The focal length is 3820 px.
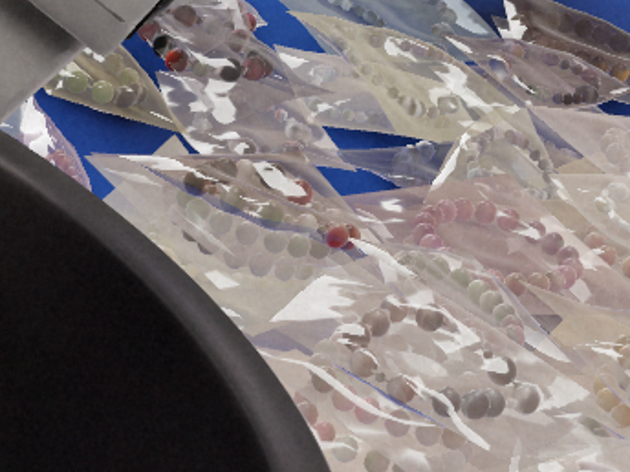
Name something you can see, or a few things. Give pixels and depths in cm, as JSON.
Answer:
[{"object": "bagged bead bracelet", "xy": [416, 96], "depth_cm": 142.7}]

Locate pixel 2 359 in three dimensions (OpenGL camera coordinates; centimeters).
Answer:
(-8.5, -3.4, -103.7)

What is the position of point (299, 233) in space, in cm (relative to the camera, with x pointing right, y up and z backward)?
(-0.5, 0.1, -122.5)

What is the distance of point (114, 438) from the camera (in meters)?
1.011

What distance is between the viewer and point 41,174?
3.434 ft

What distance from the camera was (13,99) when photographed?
78.1cm

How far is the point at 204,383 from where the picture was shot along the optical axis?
39.15 inches

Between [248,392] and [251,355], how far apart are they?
0.021 m

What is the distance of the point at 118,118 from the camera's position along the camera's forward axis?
4.420 feet

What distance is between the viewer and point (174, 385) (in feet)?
3.286

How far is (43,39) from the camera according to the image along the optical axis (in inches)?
30.95

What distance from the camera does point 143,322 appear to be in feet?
3.329
